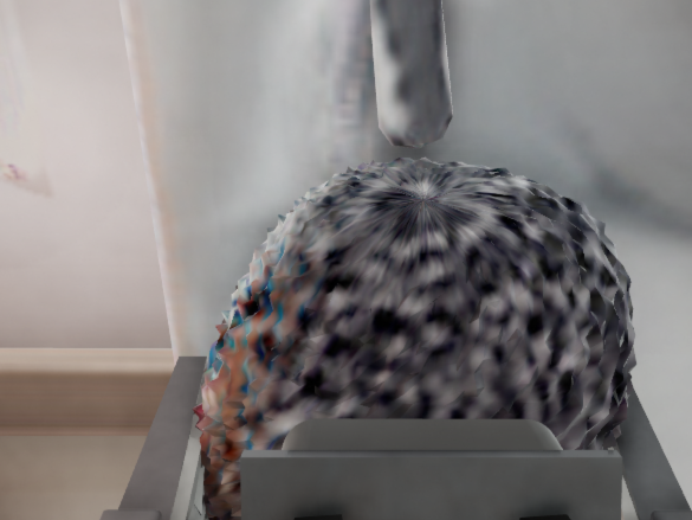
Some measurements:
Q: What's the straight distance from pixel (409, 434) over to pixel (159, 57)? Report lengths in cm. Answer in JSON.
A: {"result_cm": 9.0}
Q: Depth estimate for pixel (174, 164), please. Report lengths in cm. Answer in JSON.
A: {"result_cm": 17.2}
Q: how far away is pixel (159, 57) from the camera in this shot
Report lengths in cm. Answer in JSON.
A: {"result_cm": 16.0}
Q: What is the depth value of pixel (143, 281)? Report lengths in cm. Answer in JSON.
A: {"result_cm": 46.2}
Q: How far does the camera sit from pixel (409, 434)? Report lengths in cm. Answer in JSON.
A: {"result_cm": 8.9}
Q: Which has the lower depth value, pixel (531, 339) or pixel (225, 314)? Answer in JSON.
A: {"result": "pixel (531, 339)"}
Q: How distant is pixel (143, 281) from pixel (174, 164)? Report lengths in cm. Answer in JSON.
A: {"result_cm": 29.6}
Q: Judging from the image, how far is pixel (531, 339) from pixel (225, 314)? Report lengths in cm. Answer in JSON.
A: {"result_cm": 4.9}
